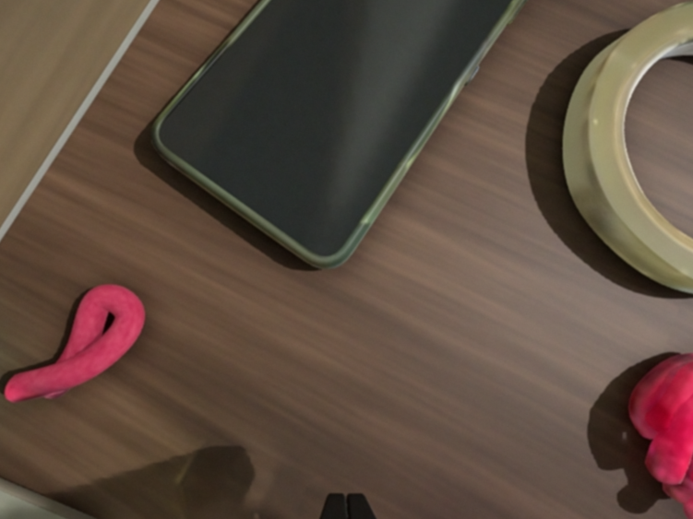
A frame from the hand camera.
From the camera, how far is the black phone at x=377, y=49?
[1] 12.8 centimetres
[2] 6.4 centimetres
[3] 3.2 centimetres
[1] 12.8 centimetres
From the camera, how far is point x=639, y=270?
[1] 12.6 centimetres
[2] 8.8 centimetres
[1] 12.6 centimetres
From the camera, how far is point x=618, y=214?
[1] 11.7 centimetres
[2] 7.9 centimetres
[1] 11.7 centimetres
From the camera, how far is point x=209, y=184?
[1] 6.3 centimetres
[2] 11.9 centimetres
[2] 11.9 centimetres
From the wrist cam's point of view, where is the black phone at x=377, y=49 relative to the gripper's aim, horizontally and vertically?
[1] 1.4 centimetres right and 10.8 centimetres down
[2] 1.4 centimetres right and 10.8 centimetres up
[2] 1.4 centimetres right and 10.8 centimetres up
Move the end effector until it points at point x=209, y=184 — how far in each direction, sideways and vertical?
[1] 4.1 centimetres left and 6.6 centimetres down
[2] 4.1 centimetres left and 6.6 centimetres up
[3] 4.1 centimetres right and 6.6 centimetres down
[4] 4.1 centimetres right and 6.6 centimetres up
[2] 4.1 centimetres left and 6.6 centimetres up
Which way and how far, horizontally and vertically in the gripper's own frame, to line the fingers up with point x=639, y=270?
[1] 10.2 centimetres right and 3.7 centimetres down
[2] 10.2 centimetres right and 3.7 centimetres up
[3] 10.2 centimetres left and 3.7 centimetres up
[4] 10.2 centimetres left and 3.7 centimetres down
[2] 10.2 centimetres right and 3.7 centimetres up
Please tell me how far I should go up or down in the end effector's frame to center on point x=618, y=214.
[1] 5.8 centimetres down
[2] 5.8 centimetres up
[2] 5.8 centimetres up
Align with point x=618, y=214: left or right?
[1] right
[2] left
[1] right
